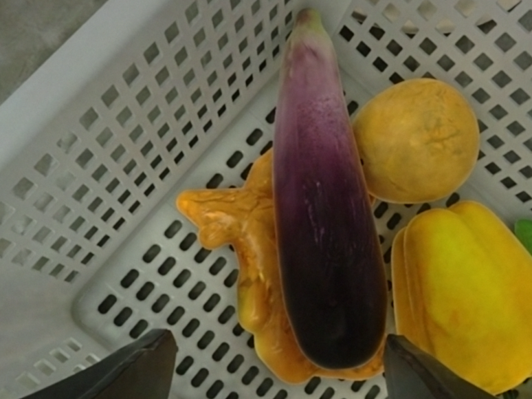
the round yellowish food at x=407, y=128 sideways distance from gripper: right by 52 millimeters
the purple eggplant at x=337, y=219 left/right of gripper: right
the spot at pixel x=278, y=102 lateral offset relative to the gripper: left by 5 millimeters
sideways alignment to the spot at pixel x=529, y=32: right by 99 millimeters
